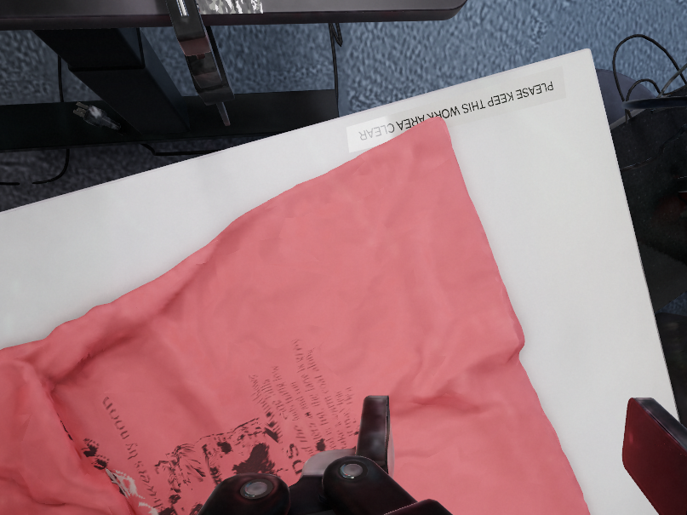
shift to point the gripper at the spot at x=345, y=163 = 2.6 inches left, then 2.8 inches up
side offset from the jaws to the spot at x=622, y=320 = 6.4 inches right
fingertip plane to the spot at x=441, y=437 = 10.3 inches
remaining stroke from the gripper tips to the spot at x=622, y=320 = 12.1 inches
